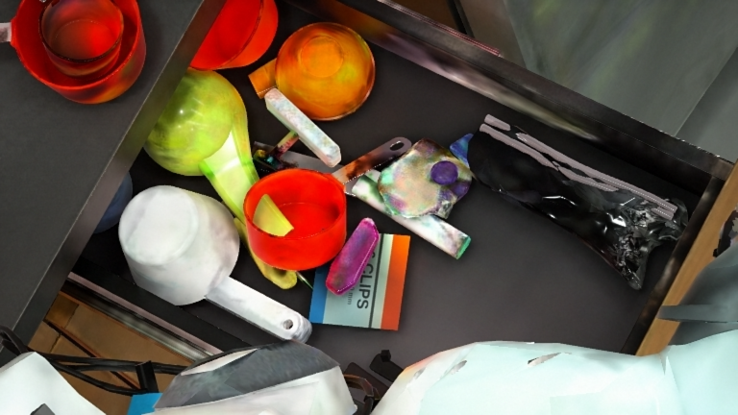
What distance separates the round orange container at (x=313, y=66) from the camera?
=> Around 1.64 meters.
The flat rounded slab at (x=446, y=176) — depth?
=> Around 1.63 meters.
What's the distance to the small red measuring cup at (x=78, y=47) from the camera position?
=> Around 1.57 meters.
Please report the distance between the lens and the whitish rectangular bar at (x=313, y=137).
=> Around 1.63 meters.
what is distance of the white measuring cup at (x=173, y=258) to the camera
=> Around 1.60 meters.
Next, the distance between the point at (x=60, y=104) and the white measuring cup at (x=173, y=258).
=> Around 0.14 meters.
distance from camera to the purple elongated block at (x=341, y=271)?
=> Around 1.62 meters.
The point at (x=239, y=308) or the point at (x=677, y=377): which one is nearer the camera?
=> The point at (x=677, y=377).
